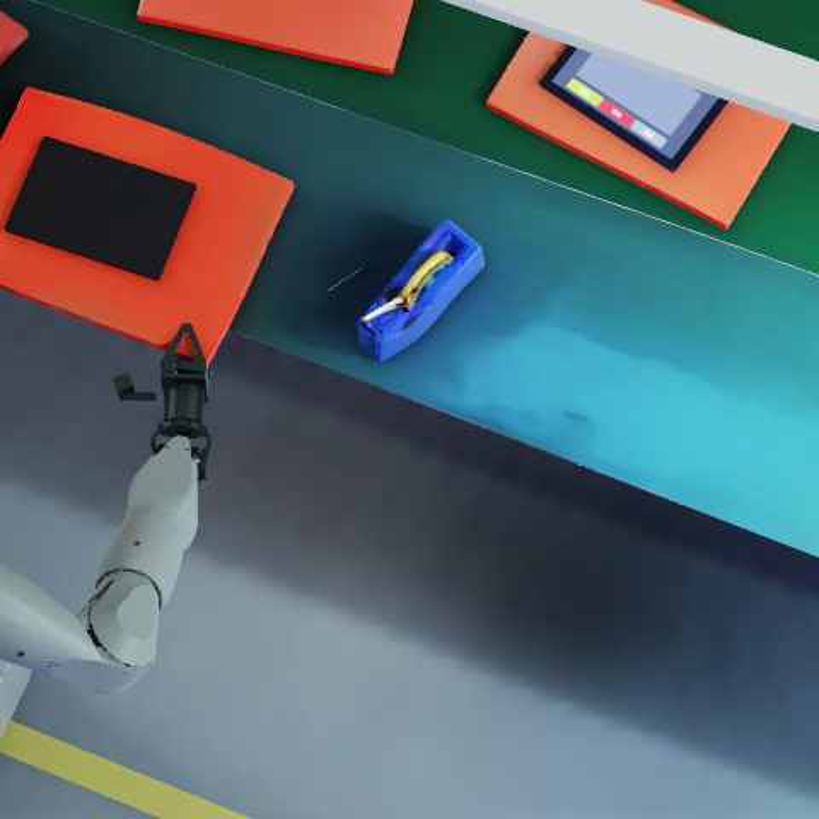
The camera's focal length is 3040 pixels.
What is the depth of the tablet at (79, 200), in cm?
462.5
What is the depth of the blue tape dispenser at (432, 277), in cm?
445.1
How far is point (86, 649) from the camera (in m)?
3.948
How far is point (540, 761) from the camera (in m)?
5.071
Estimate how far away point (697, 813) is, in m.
5.031
